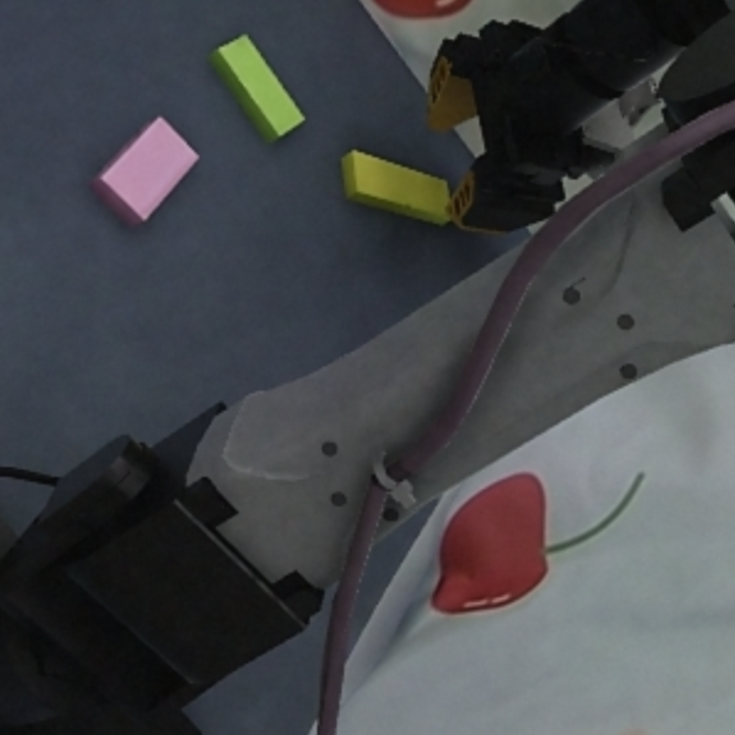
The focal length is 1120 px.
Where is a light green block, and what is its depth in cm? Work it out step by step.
Position in the image: (274, 99)
Endpoints: (225, 44), (286, 132)
Span in the image = sqrt((286 - 225)^2 + (132 - 44)^2) = 107 px
True span: about 6.3 cm
Depth = focal length * true span / span in the image = 1120 * 6.3 / 107 = 65.9 cm
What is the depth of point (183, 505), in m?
0.361
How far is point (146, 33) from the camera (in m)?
0.641
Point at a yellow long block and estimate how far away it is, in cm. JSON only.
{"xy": [424, 190], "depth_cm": 77.8}
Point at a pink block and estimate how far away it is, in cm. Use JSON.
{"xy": [126, 195], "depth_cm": 57.4}
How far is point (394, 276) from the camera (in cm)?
74.0
